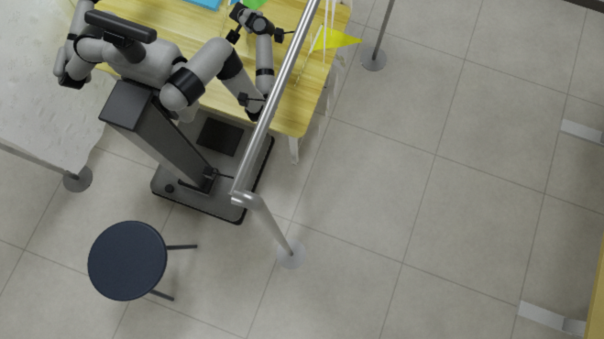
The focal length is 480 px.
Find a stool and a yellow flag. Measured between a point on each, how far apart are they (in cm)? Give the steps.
Stool: pixel (127, 264), depth ≈ 193.3 cm
Yellow flag: pixel (338, 37), depth ≈ 192.8 cm
Offset in the image plane ≈ 125.7 cm
Depth offset = 193.3 − 192.8 = 0.5 cm
Distance = √(offset in the image plane² + depth offset²) = √(125.7² + 0.5²) = 125.7 cm
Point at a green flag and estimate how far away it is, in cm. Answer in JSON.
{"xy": [252, 2], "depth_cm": 196.6}
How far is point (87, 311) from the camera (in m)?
2.309
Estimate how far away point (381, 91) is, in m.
2.664
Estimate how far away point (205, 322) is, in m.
2.305
